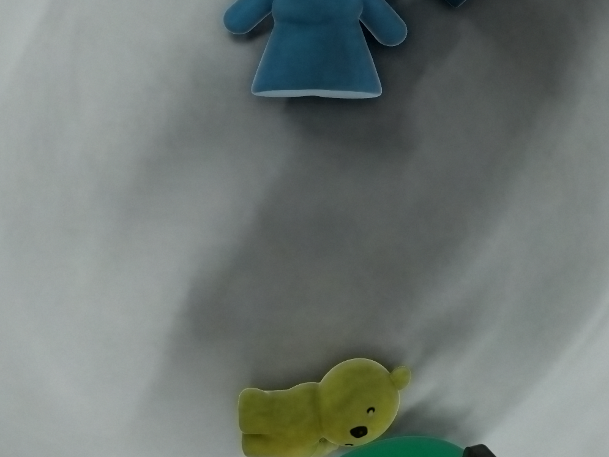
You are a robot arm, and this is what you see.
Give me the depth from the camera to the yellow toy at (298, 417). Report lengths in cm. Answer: roughly 12.4 centimetres
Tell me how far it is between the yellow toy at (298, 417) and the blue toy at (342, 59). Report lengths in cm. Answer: roughly 14.5 centimetres
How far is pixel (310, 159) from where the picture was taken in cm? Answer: roughly 12.9 centimetres
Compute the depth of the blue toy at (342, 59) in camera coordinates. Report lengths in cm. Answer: roughly 9.2 centimetres
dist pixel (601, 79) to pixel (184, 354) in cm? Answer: roughly 30.0 centimetres
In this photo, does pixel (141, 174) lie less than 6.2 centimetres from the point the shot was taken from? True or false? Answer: false
